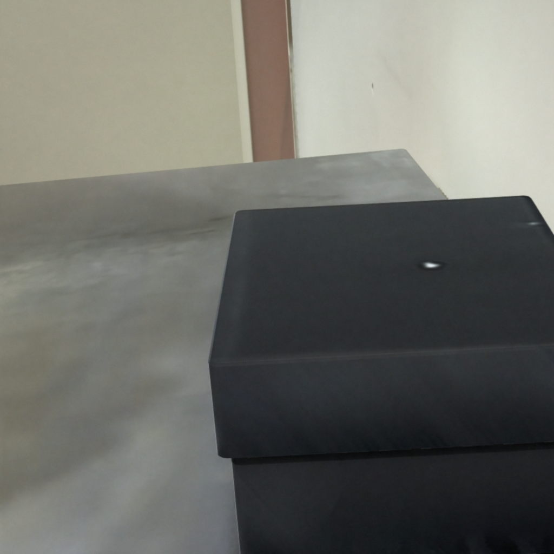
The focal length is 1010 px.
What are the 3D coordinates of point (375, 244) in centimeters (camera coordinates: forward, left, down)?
(29.2, -2.9, -1.0)

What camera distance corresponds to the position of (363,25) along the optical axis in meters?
0.784

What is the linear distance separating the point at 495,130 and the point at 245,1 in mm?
1616

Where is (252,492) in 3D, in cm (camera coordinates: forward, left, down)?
(25.0, 0.6, 5.3)

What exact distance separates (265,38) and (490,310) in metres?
1.447

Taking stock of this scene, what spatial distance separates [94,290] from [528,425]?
239mm

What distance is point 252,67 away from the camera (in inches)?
78.68

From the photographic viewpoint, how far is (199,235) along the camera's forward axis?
48.4 cm

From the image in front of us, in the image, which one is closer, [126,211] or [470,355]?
[470,355]

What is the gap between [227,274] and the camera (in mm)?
279

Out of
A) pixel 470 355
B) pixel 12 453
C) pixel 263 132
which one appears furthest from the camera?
pixel 263 132

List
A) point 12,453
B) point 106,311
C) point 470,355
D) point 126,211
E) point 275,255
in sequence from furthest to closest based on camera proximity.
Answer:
point 126,211, point 106,311, point 12,453, point 275,255, point 470,355

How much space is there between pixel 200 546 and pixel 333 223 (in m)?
0.104

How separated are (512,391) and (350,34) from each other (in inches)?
25.87

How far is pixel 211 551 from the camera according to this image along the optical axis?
0.268 meters

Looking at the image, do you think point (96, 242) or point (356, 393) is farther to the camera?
point (96, 242)

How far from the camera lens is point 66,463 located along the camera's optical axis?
0.310m

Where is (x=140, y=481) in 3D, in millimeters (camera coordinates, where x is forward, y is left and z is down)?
(299, 40, 61)

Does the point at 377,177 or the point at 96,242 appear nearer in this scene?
the point at 96,242

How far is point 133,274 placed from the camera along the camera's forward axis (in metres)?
0.445

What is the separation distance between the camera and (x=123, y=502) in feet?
0.951

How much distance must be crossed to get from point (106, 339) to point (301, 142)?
0.932 metres

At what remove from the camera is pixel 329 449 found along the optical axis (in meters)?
0.241
